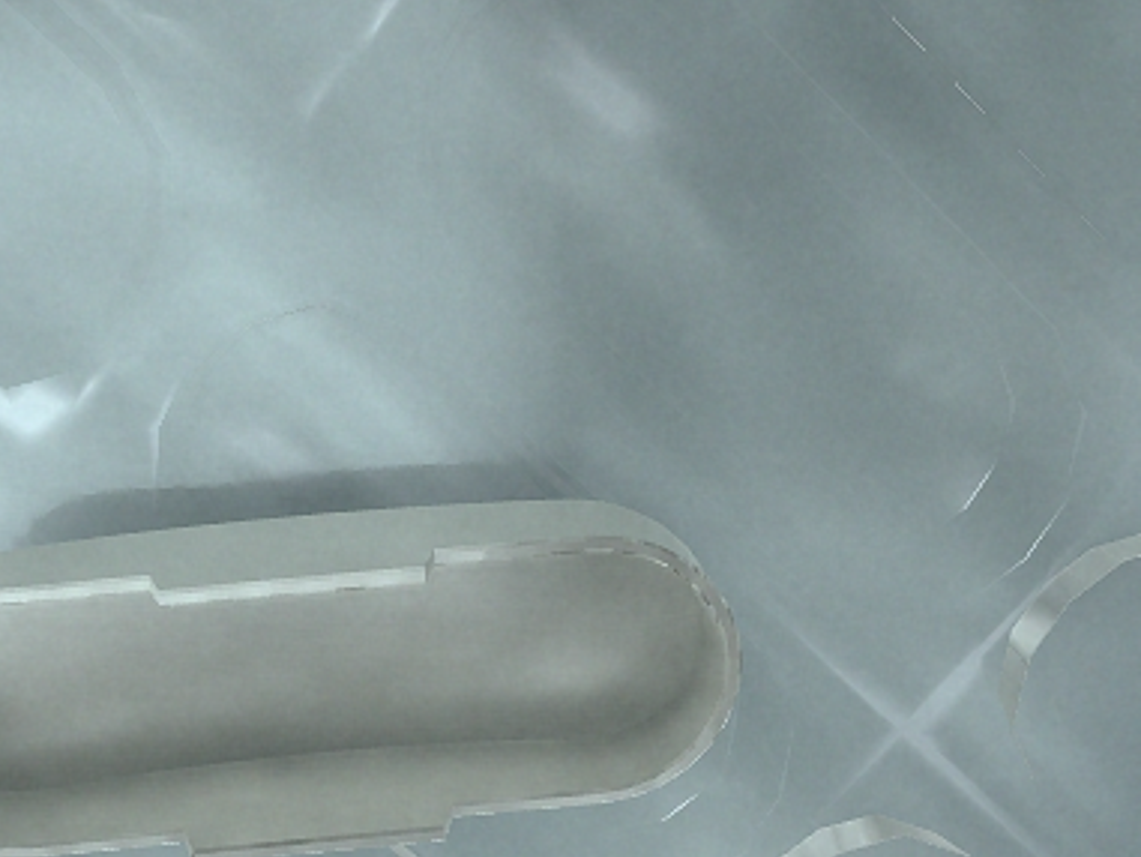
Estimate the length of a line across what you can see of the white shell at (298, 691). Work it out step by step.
Real size ≈ 2.6 cm
Endpoints: (282, 518), (314, 853)
Size in the image = √((314 - 282)² + (853 - 518)²) = 337 px
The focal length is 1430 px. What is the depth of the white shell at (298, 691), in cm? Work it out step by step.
Depth = focal length · real size / size in the image = 1430 · 2.6 / 337 = 11.0 cm
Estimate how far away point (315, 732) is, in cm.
12.2
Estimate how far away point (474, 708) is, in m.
0.122
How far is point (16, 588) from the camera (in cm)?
10.7
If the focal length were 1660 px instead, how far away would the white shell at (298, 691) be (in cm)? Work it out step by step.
Depth = focal length · real size / size in the image = 1660 · 2.6 / 337 = 12.8 cm
